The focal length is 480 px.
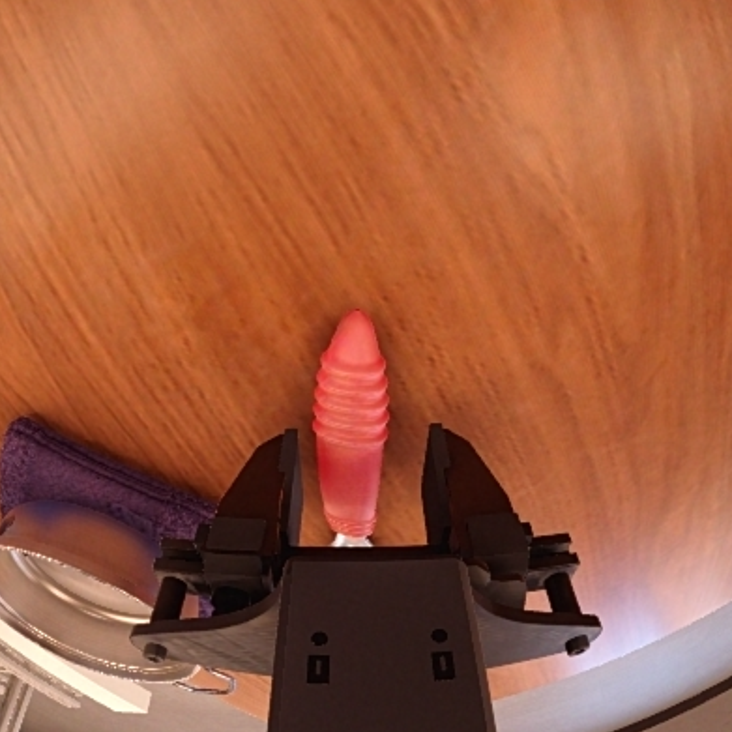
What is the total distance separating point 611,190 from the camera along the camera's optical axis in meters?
0.113

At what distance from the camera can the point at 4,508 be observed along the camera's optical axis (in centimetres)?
14.8

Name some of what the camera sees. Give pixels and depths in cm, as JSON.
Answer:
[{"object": "red handled spoon", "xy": [352, 416], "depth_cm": 12.7}, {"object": "silver pot", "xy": [92, 601], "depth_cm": 18.2}]

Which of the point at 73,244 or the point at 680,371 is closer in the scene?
the point at 73,244

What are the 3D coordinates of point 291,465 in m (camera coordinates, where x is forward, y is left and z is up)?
(0.122, 0.019, -0.026)

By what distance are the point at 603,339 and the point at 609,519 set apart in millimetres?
93

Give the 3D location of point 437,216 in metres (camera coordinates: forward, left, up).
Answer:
(0.117, -0.018, 0.037)

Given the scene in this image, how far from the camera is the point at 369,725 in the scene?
47mm

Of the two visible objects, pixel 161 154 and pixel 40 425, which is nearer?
pixel 161 154

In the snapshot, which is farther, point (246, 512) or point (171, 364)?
point (171, 364)

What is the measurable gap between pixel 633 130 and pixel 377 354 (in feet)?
0.305

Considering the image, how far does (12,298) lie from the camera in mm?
122

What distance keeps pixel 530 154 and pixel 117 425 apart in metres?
0.151

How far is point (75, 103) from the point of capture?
0.095m

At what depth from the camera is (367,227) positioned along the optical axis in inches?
4.63

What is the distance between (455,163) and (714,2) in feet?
0.314

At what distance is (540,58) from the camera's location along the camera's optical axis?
0.096 meters

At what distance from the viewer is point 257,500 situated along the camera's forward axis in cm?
10.9
